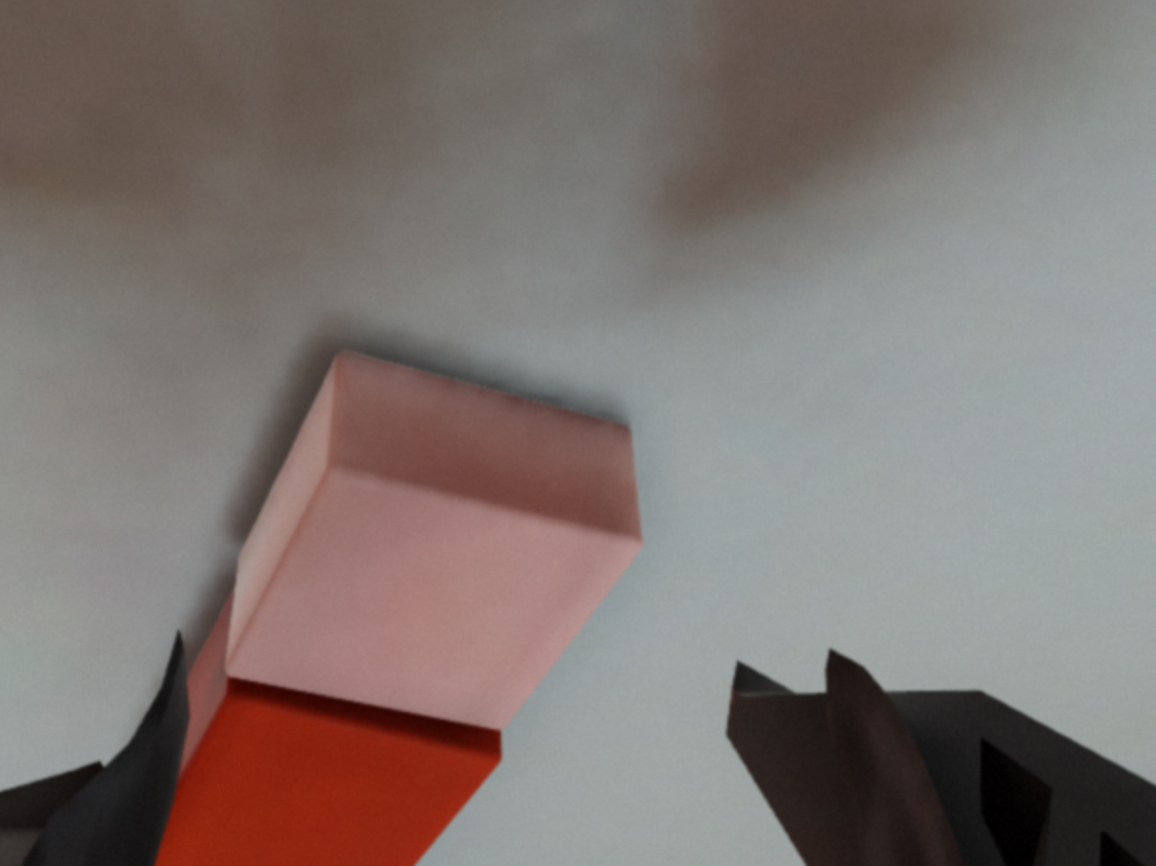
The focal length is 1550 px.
What's the z-distance of the small pink block at (507, 497) from the camera?
Answer:
128 millimetres
What's the minimum gripper opening that fits around the small pink block at (507, 497)?
Answer:
32 millimetres
